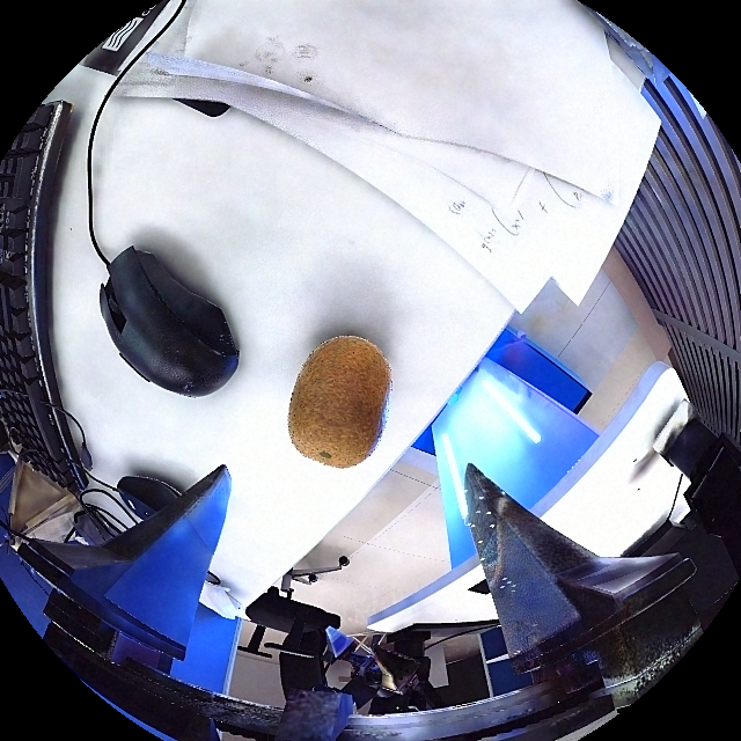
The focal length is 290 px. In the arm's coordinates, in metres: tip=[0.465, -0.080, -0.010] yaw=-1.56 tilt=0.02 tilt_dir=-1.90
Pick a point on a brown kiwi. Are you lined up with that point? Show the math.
Brown kiwi: at (337, 375)
Spot straight below the gripper: (342, 442)
Error right in the image ≈ -0.002 m
Error up in the image ≈ 0.022 m
Image right, in the arm's axes = (cos(yaw), sin(yaw)) = (cos(-1.56), sin(-1.56)) = (0.011, -1.000)
Image up, in the arm's axes = (-sin(yaw), cos(yaw)) = (1.000, 0.011)
Move = error right * image right + error up * image up = -0.002 * (0.011, -1.000) + 0.022 * (1.000, 0.011) = (0.022, 0.002) m
Target = tip + move = (0.465, -0.080) + (0.022, 0.002) = (0.487, -0.078) m
Distance to move = sqrt(0.022^2 + 0.002^2) = 0.022 m
Lined up (within 0.02 m)? 0.022 >= 0.02, so no
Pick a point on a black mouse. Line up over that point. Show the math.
Black mouse: at (148, 301)
Spot straight below the gripper: (342, 442)
Error right in the image ≈ -0.108 m
Error up in the image ≈ 0.061 m
Image right, in the arm's axes = (cos(yaw), sin(yaw)) = (cos(-1.56), sin(-1.56)) = (0.011, -1.000)
Image up, in the arm's axes = (-sin(yaw), cos(yaw)) = (1.000, 0.011)
Move = error right * image right + error up * image up = -0.108 * (0.011, -1.000) + 0.061 * (1.000, 0.011) = (0.060, 0.109) m
Target = tip + move = (0.465, -0.080) + (0.060, 0.109) = (0.525, 0.029) m
Distance to move = sqrt(0.060^2 + 0.109^2) = 0.124 m
Lined up to begin with (within 0.02 m)? 0.124 >= 0.02, so no
